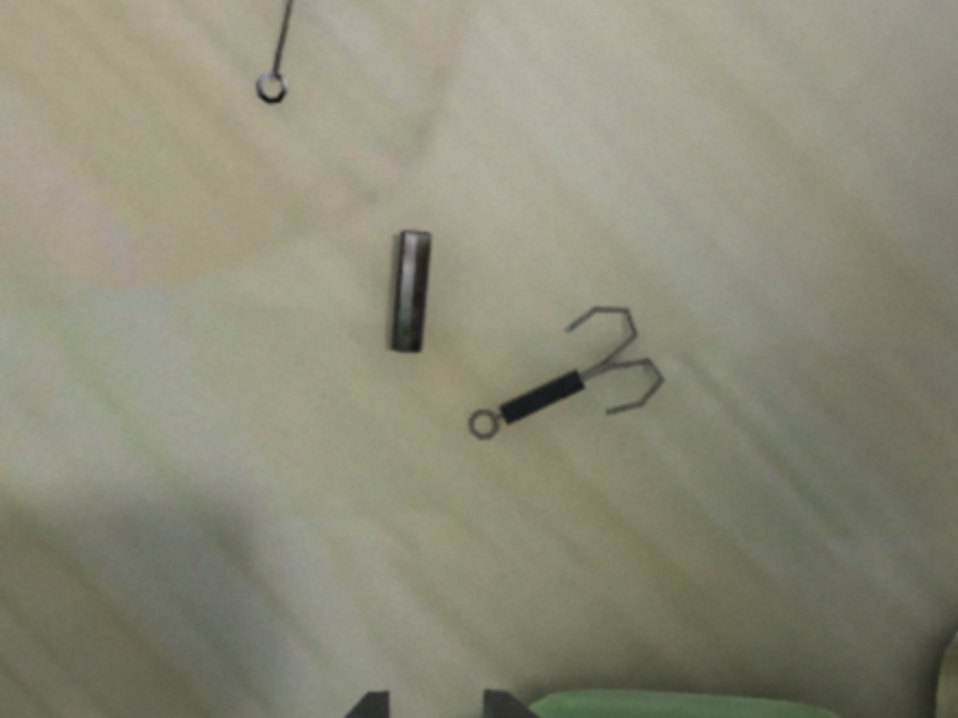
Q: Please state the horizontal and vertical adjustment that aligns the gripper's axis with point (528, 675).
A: 1.6 centimetres to the right / 3.0 centimetres down
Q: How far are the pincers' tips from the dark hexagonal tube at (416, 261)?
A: approximately 7.7 centimetres
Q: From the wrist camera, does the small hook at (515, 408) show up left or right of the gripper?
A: right
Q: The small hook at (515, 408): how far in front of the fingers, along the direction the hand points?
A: approximately 7.3 centimetres
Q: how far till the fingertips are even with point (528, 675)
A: approximately 7.7 centimetres
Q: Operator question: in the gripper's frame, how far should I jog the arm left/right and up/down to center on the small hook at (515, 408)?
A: 1.4 centimetres to the right / 1.0 centimetres up
